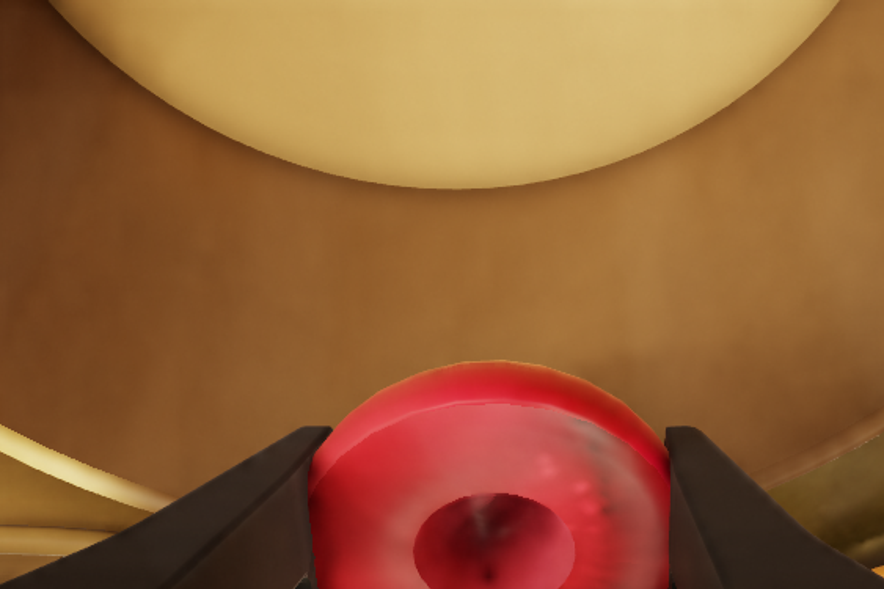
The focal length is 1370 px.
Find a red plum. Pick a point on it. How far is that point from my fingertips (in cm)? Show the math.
Where the fingertips would meet: at (502, 483), depth ≈ 12.6 cm
Red plum: at (446, 509), depth ≈ 12.1 cm
Ahead = object depth - fingertip depth = 12.1 - 12.6 = -0.5 cm
Right of the fingertips ≈ -0.5 cm
Down from the fingertips ≈ 0.2 cm
Total distance = sqrt(ahead^2 + right^2 + down^2) = sqrt((-0.5)^2 + (-0.5)^2 + 0.2^2) = 0.7 cm
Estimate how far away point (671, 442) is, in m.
0.115
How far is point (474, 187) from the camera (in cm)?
20.1
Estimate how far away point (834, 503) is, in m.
0.260
